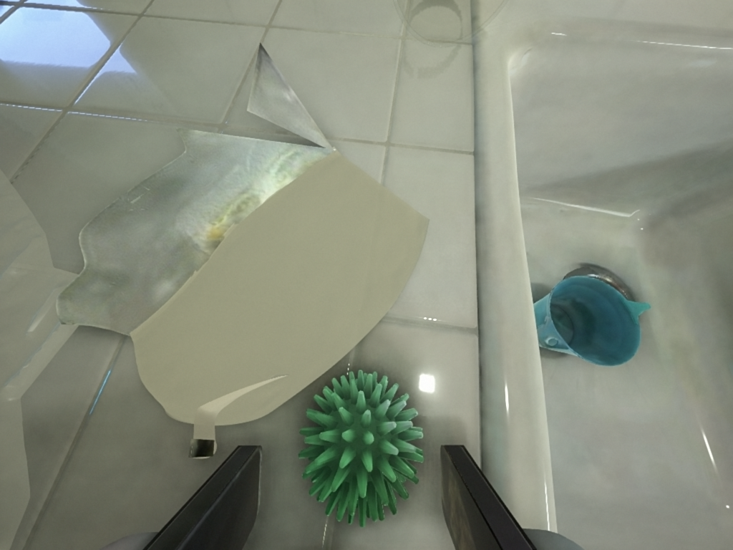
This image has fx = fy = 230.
Question: To grab the blue cup located at [607, 324], do I steer left or right?
Answer: Looks like right.

Question: To grab the flat beige panel located at [240, 304], do I steer left or right?
Answer: Looks like left.

Question: To grab point [101, 321], do I steer left or right?
Answer: Looks like left.

